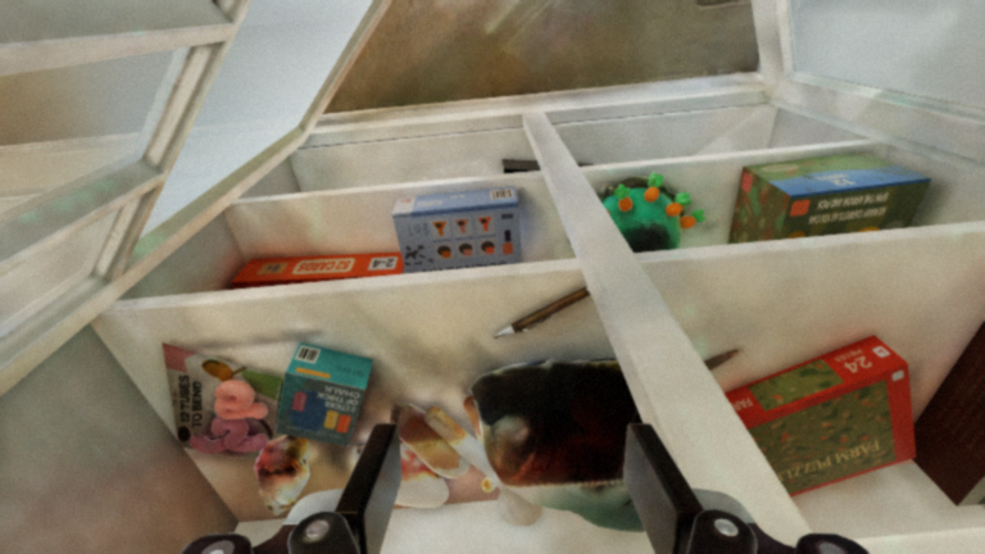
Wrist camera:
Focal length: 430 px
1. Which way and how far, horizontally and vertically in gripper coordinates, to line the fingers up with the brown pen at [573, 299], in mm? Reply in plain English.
Aligning the claw with the brown pen at [573, 299] in the gripper frame takes 79 mm to the right and 47 mm down.
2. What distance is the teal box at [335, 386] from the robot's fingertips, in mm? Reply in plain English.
The distance separating the teal box at [335, 386] from the fingertips is 361 mm.
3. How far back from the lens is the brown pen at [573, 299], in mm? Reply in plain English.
The camera depth at the brown pen at [573, 299] is 451 mm.
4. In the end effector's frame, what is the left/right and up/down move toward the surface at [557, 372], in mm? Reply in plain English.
Aligning the claw with the surface at [557, 372] in the gripper frame takes 64 mm to the right and 128 mm down.
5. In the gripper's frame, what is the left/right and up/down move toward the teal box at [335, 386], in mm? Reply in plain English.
In the tool frame, pointing the fingers straight at the teal box at [335, 386] calls for a shift of 172 mm to the left and 138 mm down.
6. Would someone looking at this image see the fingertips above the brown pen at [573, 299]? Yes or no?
No.
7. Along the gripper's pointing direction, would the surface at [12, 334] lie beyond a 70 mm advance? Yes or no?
yes
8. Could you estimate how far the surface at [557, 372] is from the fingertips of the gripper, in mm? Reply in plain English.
The separation between the fingertips and the surface at [557, 372] measures 330 mm.
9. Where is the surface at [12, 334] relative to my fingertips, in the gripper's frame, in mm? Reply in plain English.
The fingertips will meet the surface at [12, 334] after a gripper-frame move of 362 mm to the left, 33 mm down and 172 mm forward.
